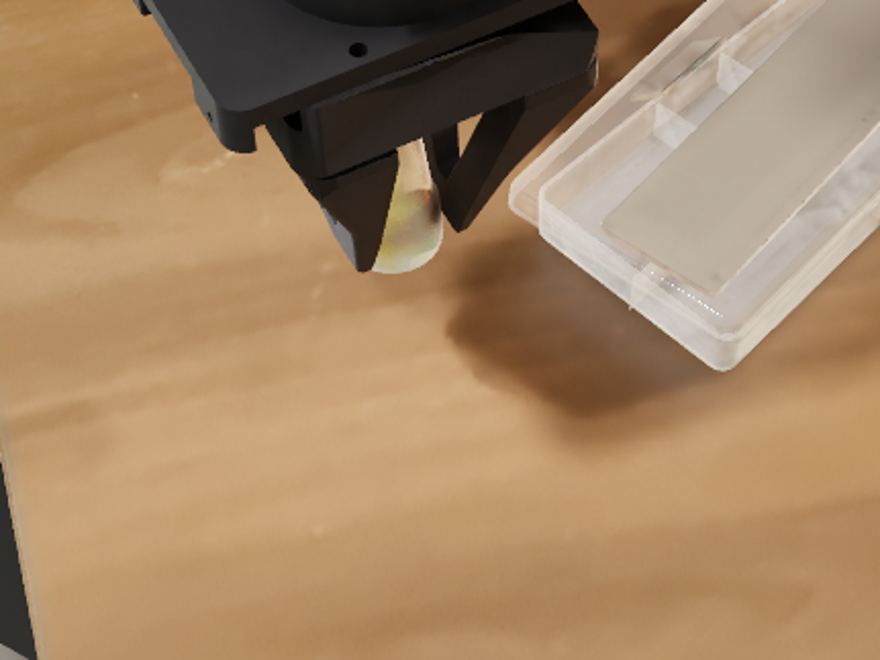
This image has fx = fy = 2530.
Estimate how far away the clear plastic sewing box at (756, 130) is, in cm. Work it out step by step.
True size ≈ 7.6 cm
Edge pixels: (667, 38), (863, 239)
Size in pixels = √((863 - 667)² + (239 - 38)²) = 281 px
Depth = focal length · true size / size in pixels = 2530 · 7.6 / 281 = 68.4 cm
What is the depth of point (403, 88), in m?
0.517
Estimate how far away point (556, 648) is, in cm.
60.0
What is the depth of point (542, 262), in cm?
67.3
